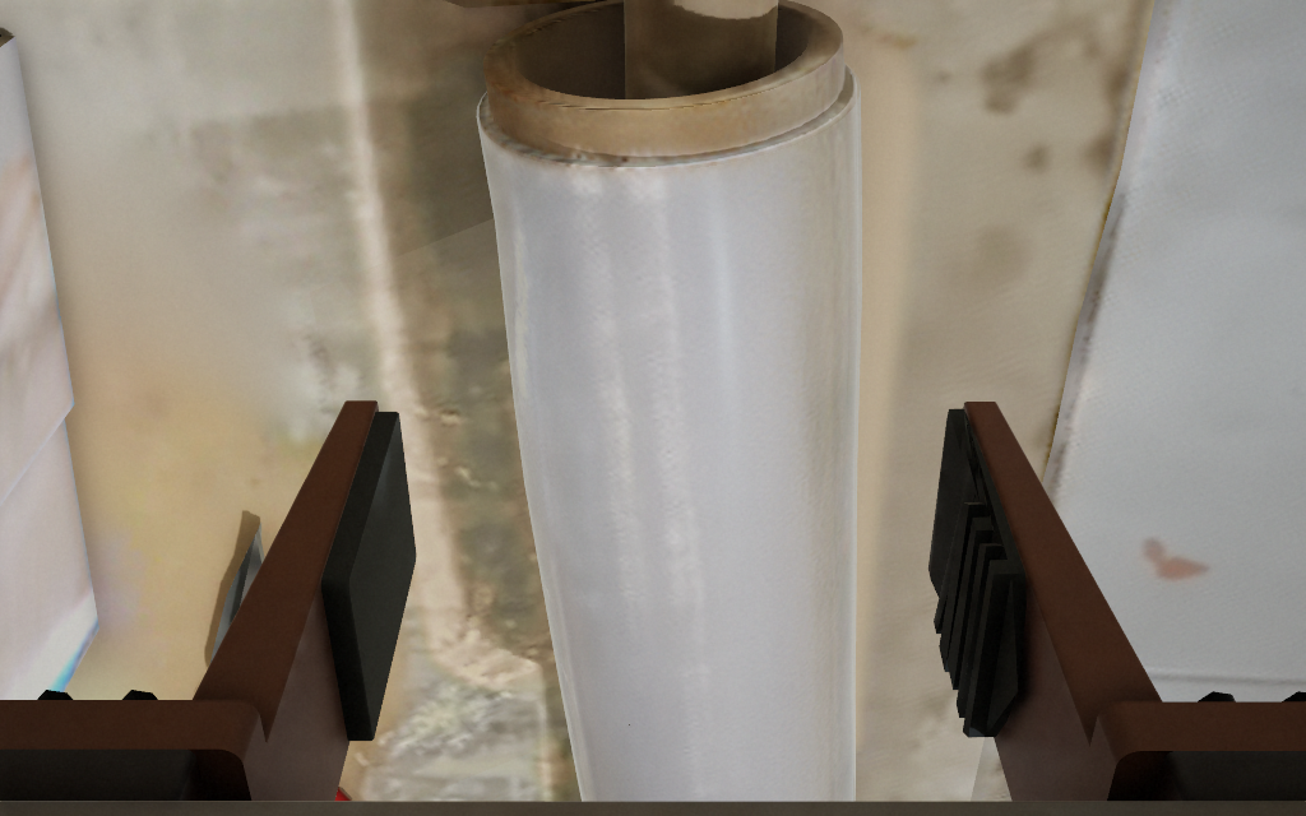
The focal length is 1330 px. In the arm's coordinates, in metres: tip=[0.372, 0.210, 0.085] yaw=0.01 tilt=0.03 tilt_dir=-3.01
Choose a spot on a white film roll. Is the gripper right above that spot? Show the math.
White film roll: at (746, 393)
Where the gripper would land: (679, 258)
Error right in the picture ~ 0.014 m
Error up in the picture ~ -0.031 m
Picture right, in the arm's axes = (cos(yaw), sin(yaw)) = (cos(0.01), sin(0.01)) = (1.000, 0.010)
Picture up, in the arm's axes = (-sin(yaw), cos(yaw)) = (-0.010, 1.000)
Move = error right * picture right + error up * picture up = 0.014 * (1.000, 0.010) + (-0.031) * (-0.010, 1.000) = (0.014, -0.031) m
Target = tip + move = (0.372, 0.210) + (0.014, -0.031) = (0.386, 0.179) m
Length of the move = sqrt(0.014**2 + (-0.031)**2) = 0.034 m
Lined up (within 0.02 m)? 0.034 >= 0.02, so no
